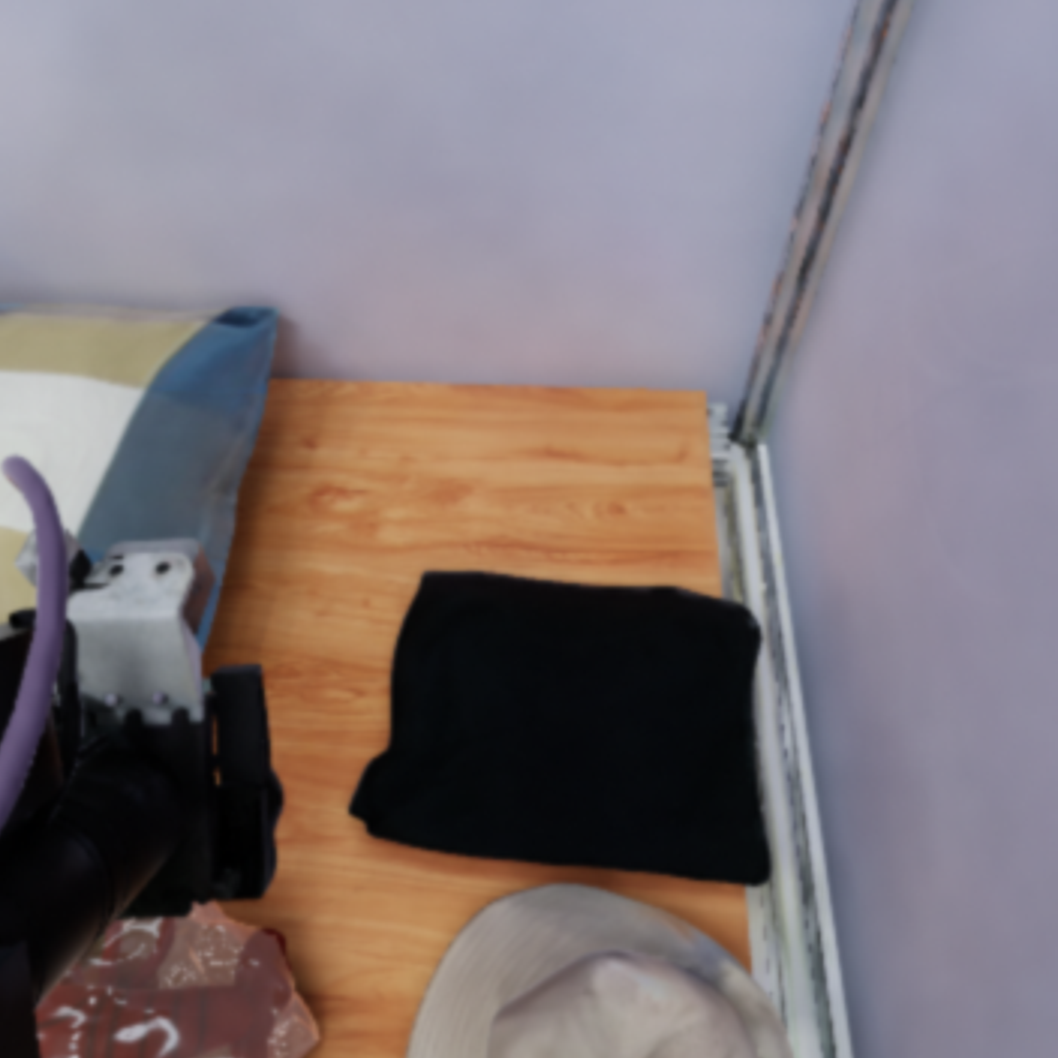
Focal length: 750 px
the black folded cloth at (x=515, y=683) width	27.7 cm
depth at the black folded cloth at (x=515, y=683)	59.5 cm
